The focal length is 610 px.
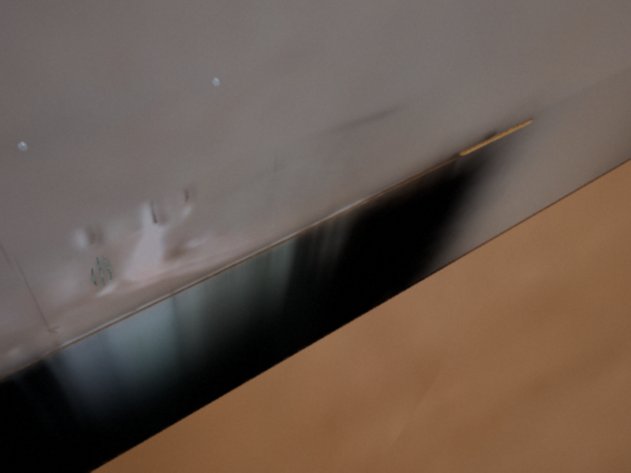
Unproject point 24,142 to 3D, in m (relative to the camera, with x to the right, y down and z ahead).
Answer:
(-0.473, -0.153, 0.996)

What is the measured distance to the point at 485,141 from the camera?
2067 millimetres

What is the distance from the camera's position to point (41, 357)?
1.457 m

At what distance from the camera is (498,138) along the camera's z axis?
2.105 meters

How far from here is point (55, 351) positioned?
1.469 m

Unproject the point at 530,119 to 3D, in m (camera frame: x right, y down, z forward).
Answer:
(0.759, -0.412, 2.163)

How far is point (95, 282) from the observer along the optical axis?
1.364m

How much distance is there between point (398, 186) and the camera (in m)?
1.921

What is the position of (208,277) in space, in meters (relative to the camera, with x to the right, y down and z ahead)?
(-0.286, 0.109, 1.642)

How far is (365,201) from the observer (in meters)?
1.868

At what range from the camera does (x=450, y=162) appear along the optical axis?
6.606 feet

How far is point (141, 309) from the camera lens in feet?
5.123

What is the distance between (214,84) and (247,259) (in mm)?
652
